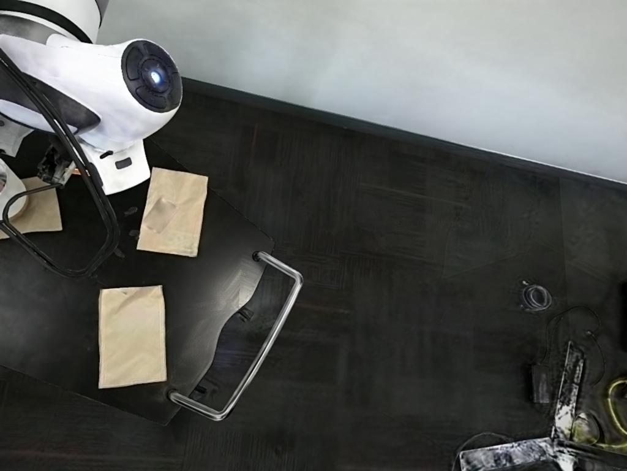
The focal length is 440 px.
What's farther from the viewpoint: the beige paper at <168, 233> or the spot at <341, 35>? spot at <341, 35>
Quick one: depth of the spot at <180, 184>? Answer in centimeters. A rough figure will do. Number only. 86
Please give distance of the beige paper at <168, 233> from the spot at <341, 35>. Answer in centimeters. A rough figure will do. Number only. 107
From this vantage point, how far off is the spot at <98, 80>? Answer in centimeters. A rough figure will do. Number only. 41
In this image, which is closer: the spot at <93, 121> or the spot at <368, 440>? spot at <93, 121>
Say whether the spot at <384, 24> is located less than 300cm from the camera that shot this. Reply YES or NO. YES
How far off is the spot at <124, 40> from whoever took this picture? Answer in centimeters. A rough figure will do. Number only. 168
